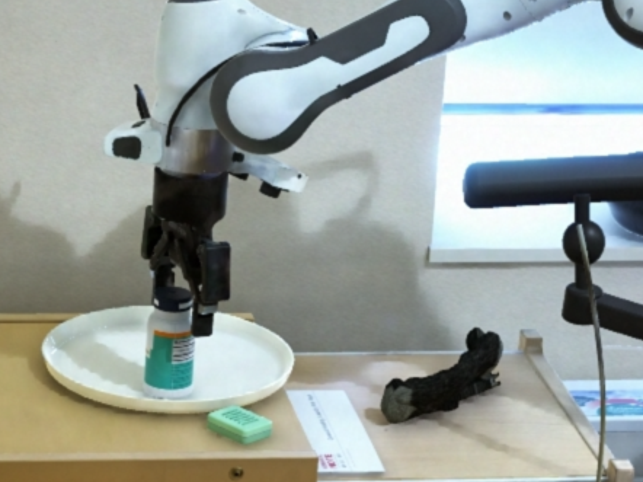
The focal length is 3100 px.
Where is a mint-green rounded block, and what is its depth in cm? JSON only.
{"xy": [227, 425], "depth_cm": 309.7}
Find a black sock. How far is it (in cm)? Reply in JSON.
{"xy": [450, 382], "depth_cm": 322.8}
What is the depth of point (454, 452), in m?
3.188
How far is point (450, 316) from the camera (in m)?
3.568
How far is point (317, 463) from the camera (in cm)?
306.6
